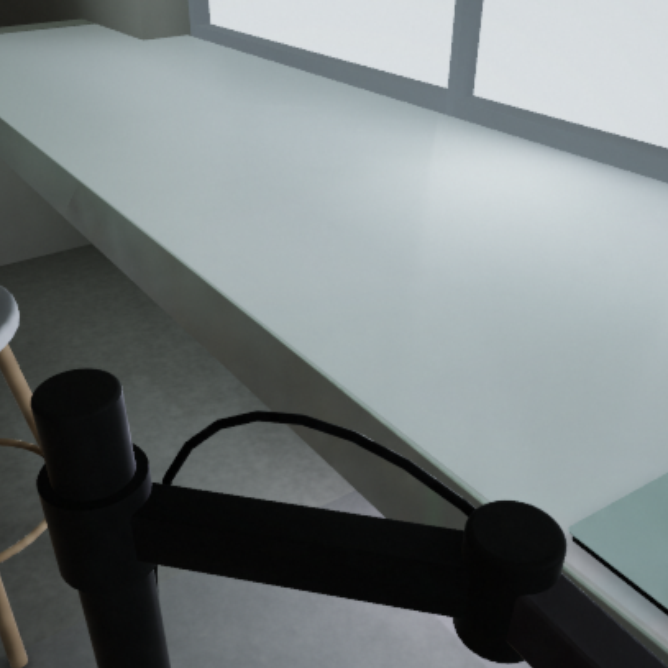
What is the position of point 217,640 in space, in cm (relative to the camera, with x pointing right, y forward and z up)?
(-22.7, 145.8, -59.7)

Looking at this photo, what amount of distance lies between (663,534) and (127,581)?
0.45 meters

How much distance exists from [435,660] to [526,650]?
4.229 ft

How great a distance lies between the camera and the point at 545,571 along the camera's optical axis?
0.811 ft

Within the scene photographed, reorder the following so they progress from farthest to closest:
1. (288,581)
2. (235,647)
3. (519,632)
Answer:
1. (235,647)
2. (288,581)
3. (519,632)

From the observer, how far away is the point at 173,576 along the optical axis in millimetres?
1594

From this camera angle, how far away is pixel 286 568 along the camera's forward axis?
0.908ft

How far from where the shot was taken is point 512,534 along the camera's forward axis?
258 mm

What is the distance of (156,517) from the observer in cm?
28.0

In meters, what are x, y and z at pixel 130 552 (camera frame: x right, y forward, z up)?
(-0.078, 0.287, -0.084)

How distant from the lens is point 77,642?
4.750 feet

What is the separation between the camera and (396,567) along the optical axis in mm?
265

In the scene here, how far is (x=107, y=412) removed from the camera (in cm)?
26.1

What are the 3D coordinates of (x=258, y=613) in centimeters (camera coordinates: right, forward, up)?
(-15.2, 151.7, -56.3)

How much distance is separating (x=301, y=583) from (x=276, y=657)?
1.27m

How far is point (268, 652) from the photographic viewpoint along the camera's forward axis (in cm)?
143.8

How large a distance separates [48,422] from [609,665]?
0.20 m

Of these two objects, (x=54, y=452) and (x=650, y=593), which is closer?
(x=54, y=452)

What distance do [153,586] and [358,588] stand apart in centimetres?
9.7

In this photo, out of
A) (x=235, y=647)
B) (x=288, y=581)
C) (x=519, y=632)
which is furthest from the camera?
(x=235, y=647)

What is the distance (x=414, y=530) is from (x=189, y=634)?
4.391 ft

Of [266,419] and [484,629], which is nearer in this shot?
[484,629]

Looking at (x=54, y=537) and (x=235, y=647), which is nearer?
(x=54, y=537)
